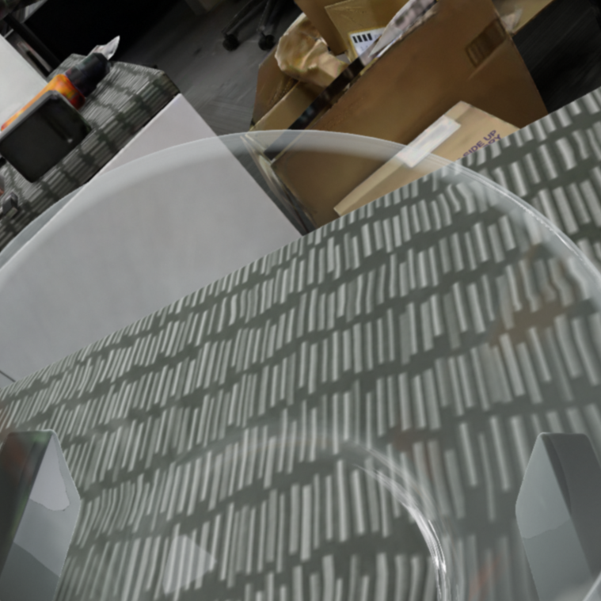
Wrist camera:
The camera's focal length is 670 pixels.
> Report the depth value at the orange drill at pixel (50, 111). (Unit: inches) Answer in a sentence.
The camera is 34.6 inches from the orange drill at pixel (50, 111).
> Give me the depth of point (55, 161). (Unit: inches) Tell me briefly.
About 35.6 inches from the camera.
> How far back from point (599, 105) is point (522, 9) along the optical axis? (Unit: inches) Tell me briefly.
34.8 inches, approximately.
